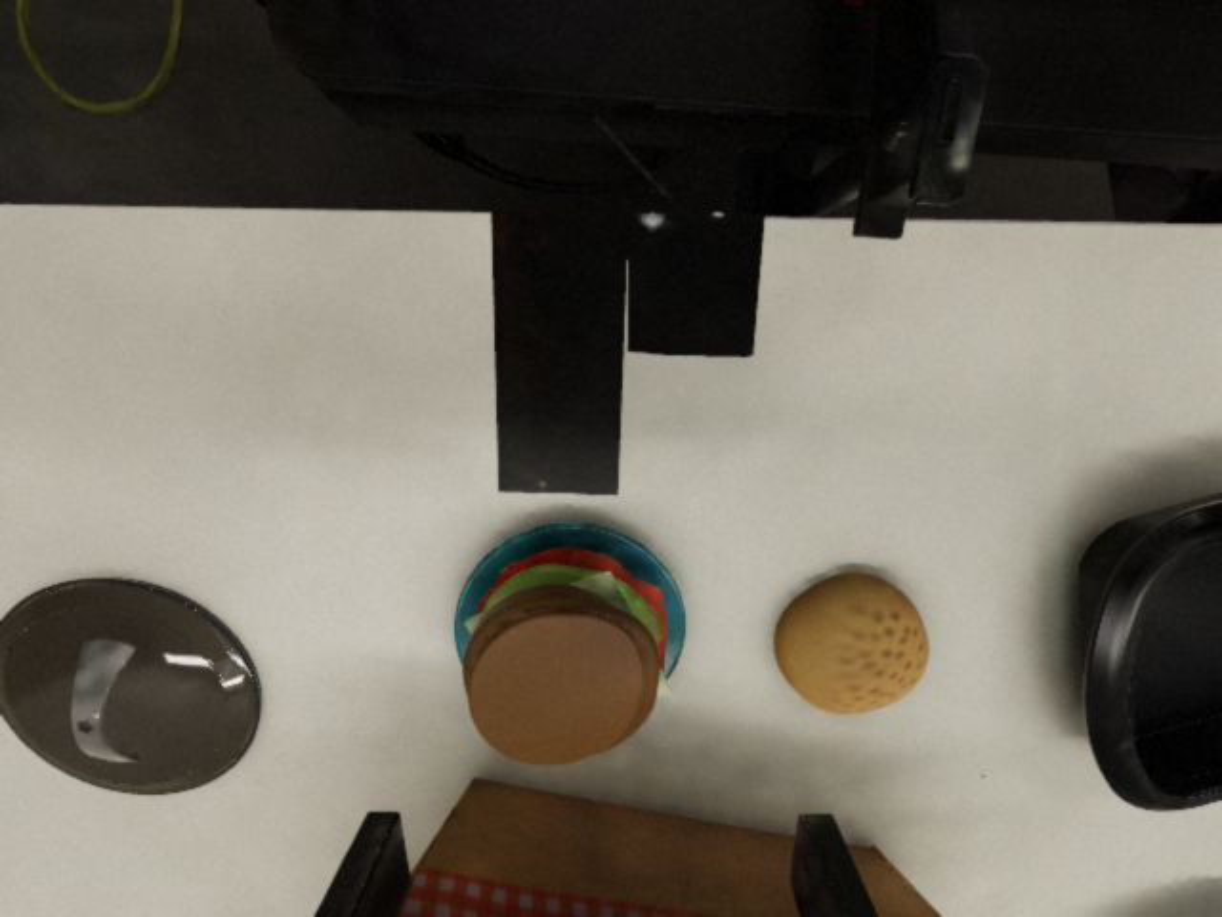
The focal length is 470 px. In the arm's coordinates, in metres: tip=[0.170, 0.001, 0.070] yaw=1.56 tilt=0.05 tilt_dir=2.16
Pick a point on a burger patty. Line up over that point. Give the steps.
Burger patty: pixel (539, 602)
Going straight down, the gripper lands at: (598, 660)
Error right in the image ≈ -0.020 m
Error up in the image ≈ 0.019 m
Image right, in the arm's axes = (cos(yaw), sin(yaw)) = (cos(1.56), sin(1.56)) = (0.011, 1.000)
Image up, in the arm's axes = (-sin(yaw), cos(yaw)) = (-1.000, 0.011)
Move = error right * image right + error up * image up = -0.020 * (0.011, 1.000) + 0.019 * (-1.000, 0.011) = (-0.019, -0.020) m
Target = tip + move = (0.170, 0.001) + (-0.019, -0.020) = (0.151, -0.019) m
Length of the move = sqrt((-0.019)^2 + (-0.020)^2) = 0.028 m
Lined up before the move (within 0.02 m)? 0.028 >= 0.02, so no
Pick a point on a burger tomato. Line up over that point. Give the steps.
Burger tomato: pixel (657, 604)
Going straight down, the gripper lands at: (598, 660)
Error right in the image ≈ 0.024 m
Error up in the image ≈ 0.004 m
Image right, in the arm's axes = (cos(yaw), sin(yaw)) = (cos(1.56), sin(1.56)) = (0.011, 1.000)
Image up, in the arm's axes = (-sin(yaw), cos(yaw)) = (-1.000, 0.011)
Move = error right * image right + error up * image up = 0.024 * (0.011, 1.000) + 0.004 * (-1.000, 0.011) = (-0.004, 0.024) m
Target = tip + move = (0.170, 0.001) + (-0.004, 0.024) = (0.166, 0.025) m
Length of the move = sqrt((-0.004)^2 + 0.024^2) = 0.024 m
Lined up before the move (within 0.02 m)? 0.024 >= 0.02, so no
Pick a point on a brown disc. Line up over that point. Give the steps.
Brown disc: pixel (543, 681)
Going straight down, the gripper lands at: (598, 660)
Error right in the image ≈ -0.019 m
Error up in the image ≈ -0.009 m
Image right, in the arm's axes = (cos(yaw), sin(yaw)) = (cos(1.56), sin(1.56)) = (0.011, 1.000)
Image up, in the arm's axes = (-sin(yaw), cos(yaw)) = (-1.000, 0.011)
Move = error right * image right + error up * image up = -0.019 * (0.011, 1.000) + (-0.009) * (-1.000, 0.011) = (0.009, -0.019) m
Target = tip + move = (0.170, 0.001) + (0.009, -0.019) = (0.179, -0.018) m
Length of the move = sqrt(0.009^2 + (-0.019)^2) = 0.021 m
Lined up before the move (within 0.02 m)? 0.021 >= 0.02, so no
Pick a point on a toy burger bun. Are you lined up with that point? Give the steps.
Toy burger bun: pixel (877, 635)
Going straight down, the gripper lands at: (598, 660)
Error right in the image ≈ 0.116 m
Error up in the image ≈ -0.012 m, ignoring height (the point only appears above the landing spot because of the viewpoint)
Image right, in the arm's axes = (cos(yaw), sin(yaw)) = (cos(1.56), sin(1.56)) = (0.011, 1.000)
Image up, in the arm's axes = (-sin(yaw), cos(yaw)) = (-1.000, 0.011)
Move = error right * image right + error up * image up = 0.116 * (0.011, 1.000) + (-0.012) * (-1.000, 0.011) = (0.013, 0.116) m
Target = tip + move = (0.170, 0.001) + (0.013, 0.116) = (0.183, 0.117) m
Length of the move = sqrt(0.013^2 + 0.116^2) = 0.117 m
Lined up (within 0.02 m)? 0.117 >= 0.02, so no
